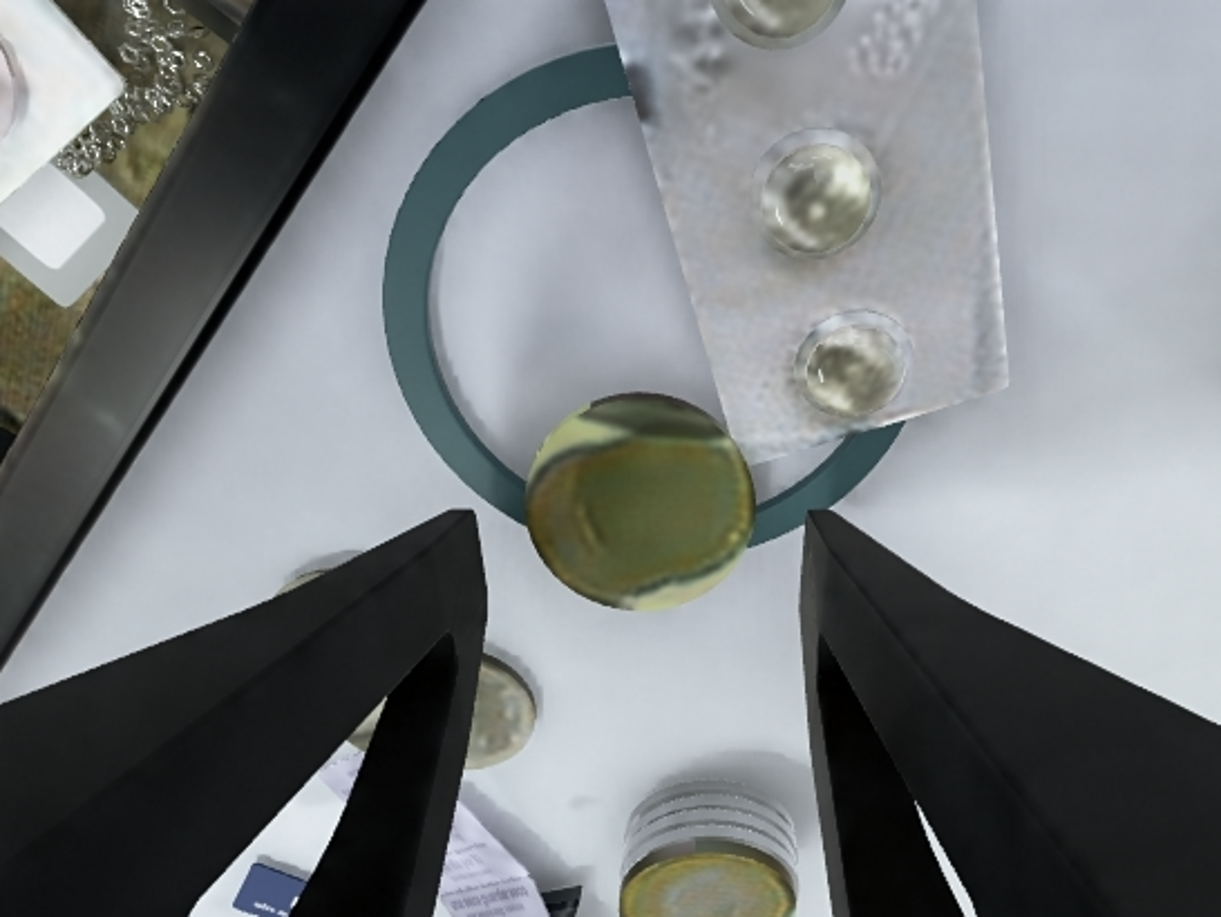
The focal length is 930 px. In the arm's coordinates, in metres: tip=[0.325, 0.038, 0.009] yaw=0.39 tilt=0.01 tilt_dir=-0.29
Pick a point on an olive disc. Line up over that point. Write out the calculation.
Olive disc: pixel (629, 464)
Going straight down, the gripper lands at: (644, 533)
Offset right in the picture ≈ -0.002 m
Offset up in the picture ≈ 0.008 m
Picture right, in the arm's axes = (cos(yaw), sin(yaw)) = (cos(0.39), sin(0.39)) = (0.925, 0.380)
Picture up, in the arm's axes = (-sin(yaw), cos(yaw)) = (-0.380, 0.925)
Move = offset right · picture right + offset up · picture up = -0.002 · (0.925, 0.380) + 0.008 · (-0.380, 0.925) = (-0.005, 0.007) m
Target = tip + move = (0.325, 0.038) + (-0.005, 0.007) = (0.320, 0.045) m
Length of the move = √((-0.005)² + 0.007²) = 0.009 m
Lined up to begin with (within 0.02 m)? 0.009 < 0.02, so yes
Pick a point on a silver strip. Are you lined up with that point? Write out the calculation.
Silver strip: pixel (886, 204)
Going straight down, the gripper lands at: (644, 533)
Offset right in the picture ≈ 0.024 m
Offset up in the picture ≈ 0.038 m
Picture right, in the arm's axes = (cos(yaw), sin(yaw)) = (cos(0.39), sin(0.39)) = (0.925, 0.380)
Picture up, in the arm's axes = (-sin(yaw), cos(yaw)) = (-0.380, 0.925)
Move = offset right · picture right + offset up · picture up = 0.024 · (0.925, 0.380) + 0.038 · (-0.380, 0.925) = (0.008, 0.044) m
Target = tip + move = (0.325, 0.038) + (0.008, 0.044) = (0.333, 0.082) m
Length of the move = √(0.008² + 0.044²) = 0.045 m
Lined up (within 0.02 m)? 0.045 ≥ 0.02, so no
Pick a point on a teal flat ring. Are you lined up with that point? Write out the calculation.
Teal flat ring: pixel (437, 177)
Going straight down, the gripper lands at: (644, 533)
Offset right in the picture ≈ -0.020 m
Offset up in the picture ≈ 0.041 m
Picture right, in the arm's axes = (cos(yaw), sin(yaw)) = (cos(0.39), sin(0.39)) = (0.925, 0.380)
Picture up, in the arm's axes = (-sin(yaw), cos(yaw)) = (-0.380, 0.925)
Move = offset right · picture right + offset up · picture up = -0.020 · (0.925, 0.380) + 0.041 · (-0.380, 0.925) = (-0.034, 0.030) m
Target = tip + move = (0.325, 0.038) + (-0.034, 0.030) = (0.291, 0.068) m
Length of the move = √((-0.034)² + 0.030²) = 0.045 m
Lined up (within 0.02 m)? 0.045 ≥ 0.02, so no
